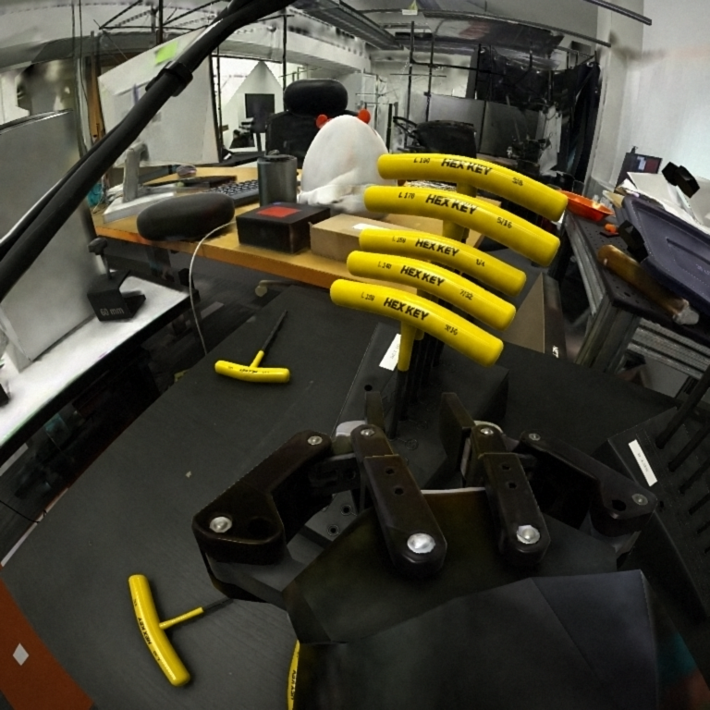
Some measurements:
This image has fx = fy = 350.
- Depth of the black box at (300, 236) from the viewer?
A: 183 mm
B: 109 mm
C: 307 mm
D: 513 mm
- D
- How far back from pixel (265, 587) is pixel (144, 479) along the optical axis?
A: 37 mm
B: 355 mm
C: 79 mm
D: 168 mm
- D
- Which has the larger distance to the camera, pixel (265, 695) or pixel (664, 538)?
A: pixel (664, 538)
B: pixel (265, 695)
- A
- Estimate how far from the lens the largest yellow wrench at (538, 193) is.
A: 169 mm
B: 293 mm
C: 507 mm
- A
- I'd like the distance from the camera to pixel (346, 655).
A: 8 mm
B: 36 mm
C: 17 mm
- B
